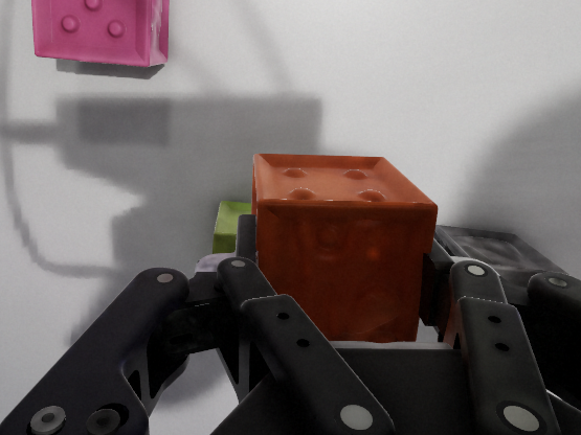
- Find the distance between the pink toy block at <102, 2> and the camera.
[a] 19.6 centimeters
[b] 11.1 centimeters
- a
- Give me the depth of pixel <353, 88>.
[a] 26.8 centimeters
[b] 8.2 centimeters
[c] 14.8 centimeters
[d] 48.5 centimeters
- a
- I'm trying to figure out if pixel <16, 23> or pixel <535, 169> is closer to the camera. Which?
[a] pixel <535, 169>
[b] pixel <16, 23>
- b
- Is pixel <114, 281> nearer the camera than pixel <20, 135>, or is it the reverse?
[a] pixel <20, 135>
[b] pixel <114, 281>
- a
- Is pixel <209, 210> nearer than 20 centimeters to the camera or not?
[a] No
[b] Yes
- a
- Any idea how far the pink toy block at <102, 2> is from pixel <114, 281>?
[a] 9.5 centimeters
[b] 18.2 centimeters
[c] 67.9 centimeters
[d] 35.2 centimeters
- b
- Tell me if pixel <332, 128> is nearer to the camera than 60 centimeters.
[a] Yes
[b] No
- a
